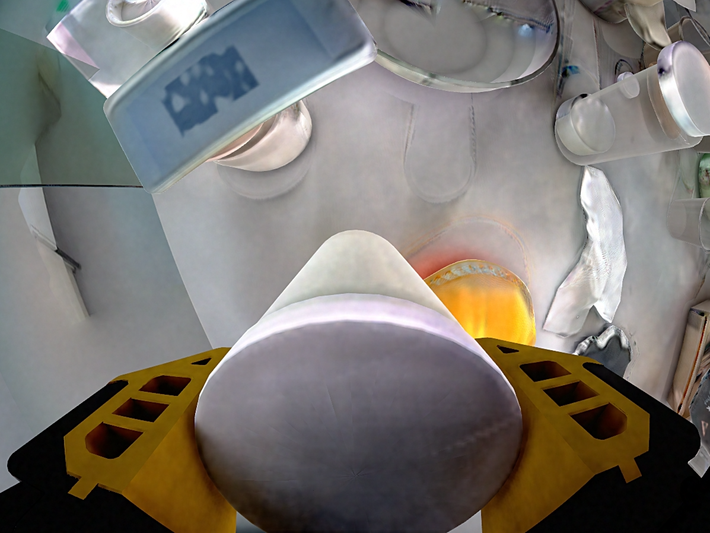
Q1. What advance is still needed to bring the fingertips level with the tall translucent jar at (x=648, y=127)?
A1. 109 millimeters.

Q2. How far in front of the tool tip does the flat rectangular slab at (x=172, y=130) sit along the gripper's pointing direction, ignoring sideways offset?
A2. 108 millimeters.

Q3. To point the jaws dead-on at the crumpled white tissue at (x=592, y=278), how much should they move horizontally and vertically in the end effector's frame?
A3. Right: 257 millimeters, down: 84 millimeters.

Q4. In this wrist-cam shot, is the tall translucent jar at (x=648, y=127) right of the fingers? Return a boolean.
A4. True

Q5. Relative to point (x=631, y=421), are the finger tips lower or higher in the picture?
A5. Higher.

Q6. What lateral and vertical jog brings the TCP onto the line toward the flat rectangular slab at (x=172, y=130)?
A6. Left: 100 millimeters, up: 51 millimeters.

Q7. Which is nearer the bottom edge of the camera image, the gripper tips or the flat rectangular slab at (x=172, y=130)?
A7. The gripper tips.

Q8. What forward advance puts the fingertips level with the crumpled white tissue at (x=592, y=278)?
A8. 164 millimeters.

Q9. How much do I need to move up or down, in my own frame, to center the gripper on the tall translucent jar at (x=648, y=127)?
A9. Up: 76 millimeters.

